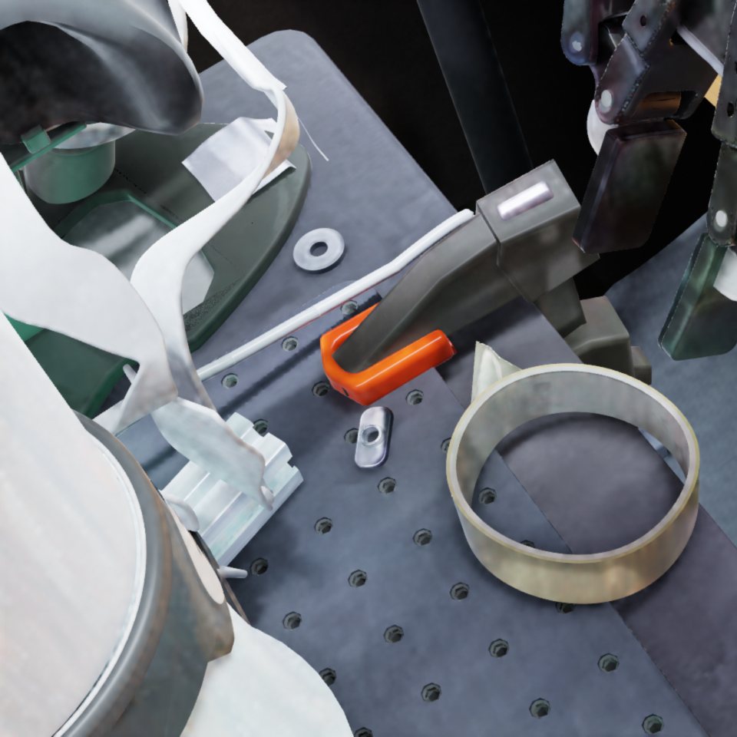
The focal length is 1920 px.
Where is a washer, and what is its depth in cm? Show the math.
Location: (330, 236)
Opposite edges: (295, 263), (343, 239)
Apparent size = sqrt((343 - 295)**2 + (263 - 239)**2) = 54 px
Actual size ~ 2.0 cm
Distance from the camera = focal length * actual size / apparent size = 1920 * 2.0 / 54 = 71.1 cm
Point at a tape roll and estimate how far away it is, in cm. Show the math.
Location: (620, 574)
Opposite edges: (446, 457), (697, 508)
Apparent size = sqrt((697 - 446)**2 + (508 - 457)**2) = 256 px
Actual size ~ 8.2 cm
Distance from the camera = focal length * actual size / apparent size = 1920 * 8.2 / 256 = 61.5 cm
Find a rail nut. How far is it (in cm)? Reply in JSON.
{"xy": [373, 421], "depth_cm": 66.5}
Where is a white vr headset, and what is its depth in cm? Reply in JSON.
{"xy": [110, 324], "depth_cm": 54.1}
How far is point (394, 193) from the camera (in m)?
0.743
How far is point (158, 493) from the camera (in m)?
0.480
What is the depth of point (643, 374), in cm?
75.9
